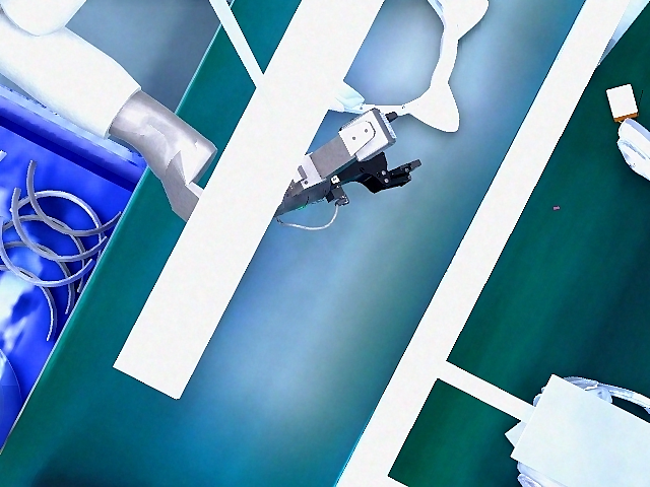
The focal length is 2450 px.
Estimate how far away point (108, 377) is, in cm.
309.5
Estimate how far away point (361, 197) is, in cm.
309.6
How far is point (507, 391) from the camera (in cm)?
308.2
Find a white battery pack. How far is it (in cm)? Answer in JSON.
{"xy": [626, 106], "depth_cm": 308.9}
